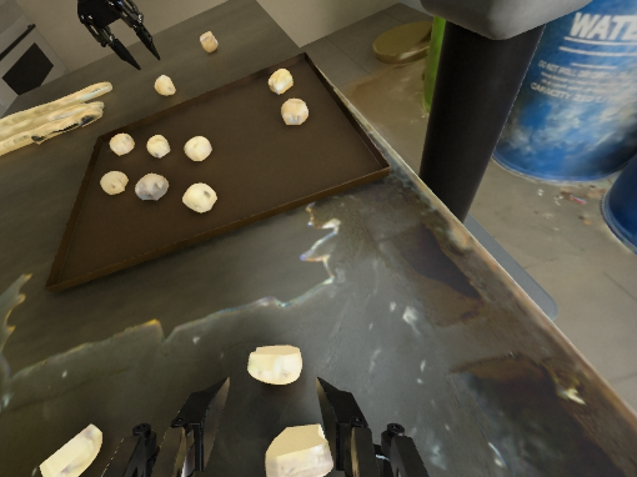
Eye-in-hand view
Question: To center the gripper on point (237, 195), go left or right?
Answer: Left

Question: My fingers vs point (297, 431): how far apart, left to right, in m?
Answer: Right by 0.017 m

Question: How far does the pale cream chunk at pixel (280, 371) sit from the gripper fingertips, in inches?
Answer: About 1.2 in

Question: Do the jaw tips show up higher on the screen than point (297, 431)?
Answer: Yes

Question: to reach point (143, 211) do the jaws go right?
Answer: No

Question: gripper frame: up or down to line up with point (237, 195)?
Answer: Up

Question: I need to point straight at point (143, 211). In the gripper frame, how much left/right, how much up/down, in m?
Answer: Left by 0.198 m / up by 0.144 m

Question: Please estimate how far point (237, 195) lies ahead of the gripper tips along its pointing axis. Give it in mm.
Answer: About 211 mm

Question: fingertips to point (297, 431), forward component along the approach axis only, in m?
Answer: About 0.021 m

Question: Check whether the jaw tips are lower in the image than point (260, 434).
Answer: No

